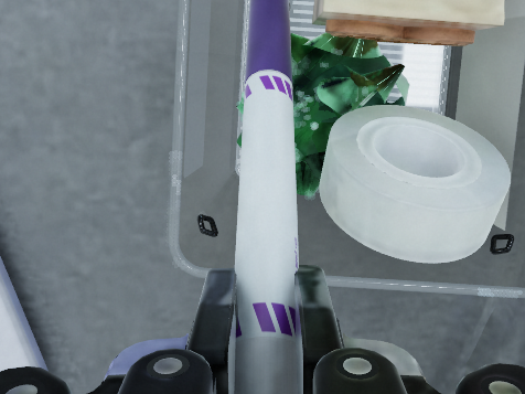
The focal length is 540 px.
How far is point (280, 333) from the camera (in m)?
0.102
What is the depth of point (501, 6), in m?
0.151
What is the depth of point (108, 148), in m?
0.211
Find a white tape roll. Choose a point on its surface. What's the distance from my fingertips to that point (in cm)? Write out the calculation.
Where the fingertips would meet: pixel (266, 311), depth ≈ 12.0 cm
White tape roll: pixel (399, 212), depth ≈ 13.9 cm
Ahead = object depth - fingertip depth = 13.9 - 12.0 = 1.9 cm
Right of the fingertips ≈ 3.4 cm
Down from the fingertips ≈ -1.9 cm
Distance = √(ahead² + right² + down²) = √(1.9² + 3.4² + (-1.9)²) = 4.3 cm
